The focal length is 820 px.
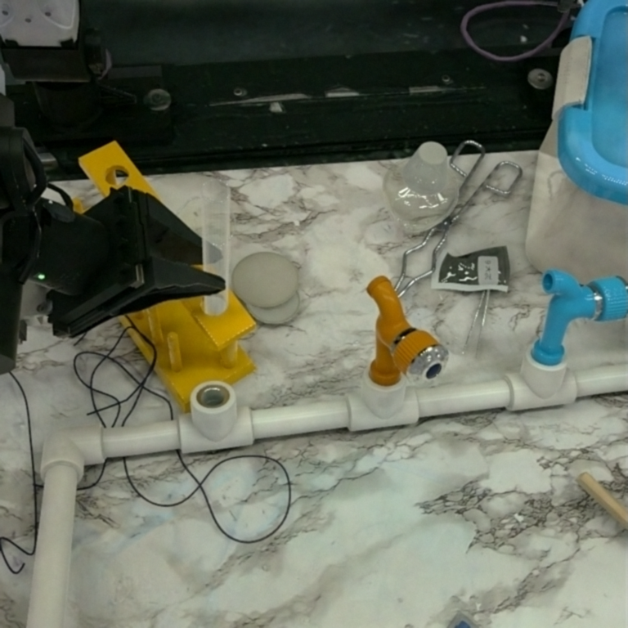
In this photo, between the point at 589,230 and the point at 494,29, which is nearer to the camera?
the point at 589,230

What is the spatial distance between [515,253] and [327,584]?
0.390 meters

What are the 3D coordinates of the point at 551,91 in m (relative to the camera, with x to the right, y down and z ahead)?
(0.269, -0.251, 0.928)

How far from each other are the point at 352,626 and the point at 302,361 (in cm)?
24.0

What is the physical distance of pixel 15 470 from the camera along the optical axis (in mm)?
705

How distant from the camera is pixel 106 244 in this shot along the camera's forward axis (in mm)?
574

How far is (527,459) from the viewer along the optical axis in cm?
75.0

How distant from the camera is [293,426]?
71.7cm

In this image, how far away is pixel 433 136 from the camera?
3.023 feet

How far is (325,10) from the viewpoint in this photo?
0.992m

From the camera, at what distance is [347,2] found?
1.002 m

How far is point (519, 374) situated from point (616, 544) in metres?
0.168

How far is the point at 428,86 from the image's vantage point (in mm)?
949

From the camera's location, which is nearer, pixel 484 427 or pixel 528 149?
pixel 484 427

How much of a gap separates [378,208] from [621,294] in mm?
276

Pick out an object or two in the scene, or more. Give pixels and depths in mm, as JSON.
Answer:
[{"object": "clear container", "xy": [401, 210], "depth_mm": 809}, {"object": "clear test tube", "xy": [218, 190], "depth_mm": 561}, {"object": "grey round disc", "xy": [265, 275], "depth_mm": 801}, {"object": "small dark packet", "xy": [455, 270], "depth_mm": 825}, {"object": "orange faucet", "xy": [428, 364], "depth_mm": 627}, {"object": "blue faucet", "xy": [603, 300], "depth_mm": 694}]

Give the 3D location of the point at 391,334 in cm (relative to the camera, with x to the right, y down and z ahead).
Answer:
(6.2, 1.6, 65.6)

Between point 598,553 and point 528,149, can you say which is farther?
point 528,149
